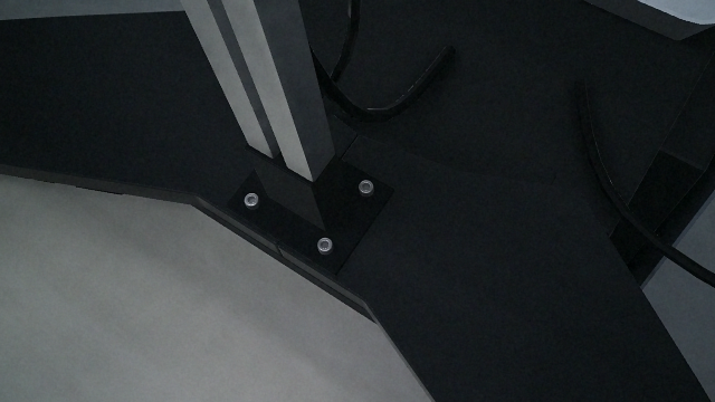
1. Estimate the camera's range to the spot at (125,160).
417 mm
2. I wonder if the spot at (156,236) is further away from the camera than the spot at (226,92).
Yes
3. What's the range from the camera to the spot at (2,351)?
411 mm
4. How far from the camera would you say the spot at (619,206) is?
386 mm
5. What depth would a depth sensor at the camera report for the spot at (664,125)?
420 mm
